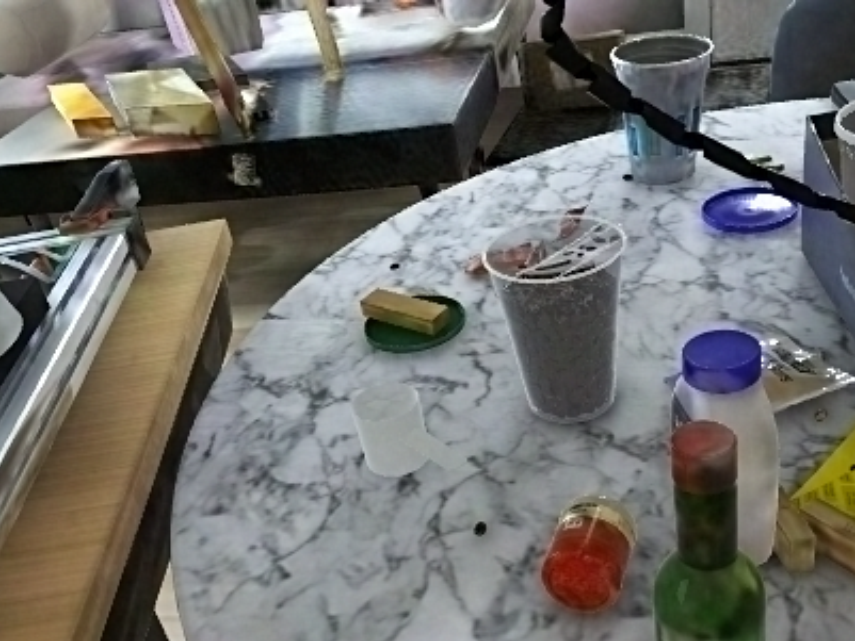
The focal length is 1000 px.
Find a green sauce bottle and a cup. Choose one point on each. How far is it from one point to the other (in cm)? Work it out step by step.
Green sauce bottle: at (732, 607), depth ≈ 40.8 cm
Cup: at (568, 311), depth ≈ 63.9 cm
Offset in the image plane ≈ 15.5 cm
Depth offset = 63.9 − 40.8 = 23.1 cm
Total distance = √(offset in the image plane² + depth offset²) = √(15.5² + 23.1²) = 27.8 cm
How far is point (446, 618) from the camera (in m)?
0.569
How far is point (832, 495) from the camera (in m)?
0.596
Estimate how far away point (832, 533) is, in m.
0.549
